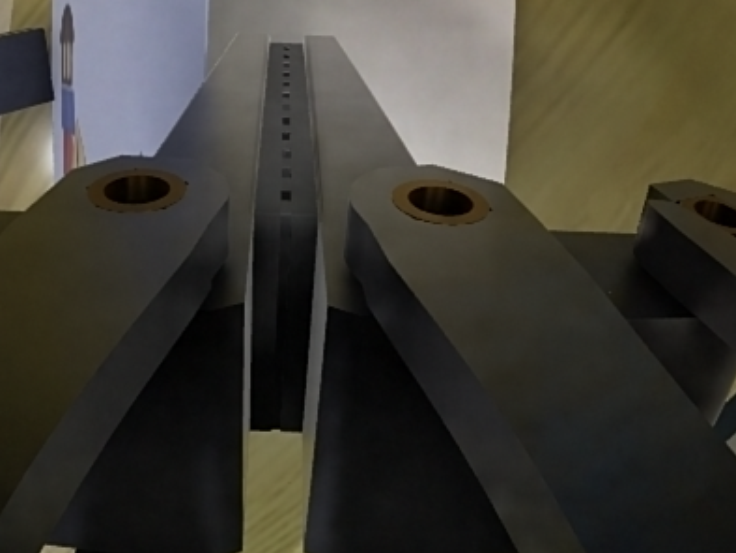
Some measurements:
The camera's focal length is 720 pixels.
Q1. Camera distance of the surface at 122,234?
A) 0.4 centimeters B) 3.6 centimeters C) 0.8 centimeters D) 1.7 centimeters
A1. B)

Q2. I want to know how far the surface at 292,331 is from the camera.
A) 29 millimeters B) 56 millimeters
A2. B)

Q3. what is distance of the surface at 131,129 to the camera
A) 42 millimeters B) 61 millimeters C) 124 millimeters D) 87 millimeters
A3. C)

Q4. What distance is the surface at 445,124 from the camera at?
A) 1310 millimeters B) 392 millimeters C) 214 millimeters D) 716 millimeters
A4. C)

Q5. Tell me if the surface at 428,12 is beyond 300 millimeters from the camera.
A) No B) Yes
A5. A)

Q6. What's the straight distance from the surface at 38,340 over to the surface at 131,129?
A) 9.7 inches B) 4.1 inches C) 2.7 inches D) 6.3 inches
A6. B)

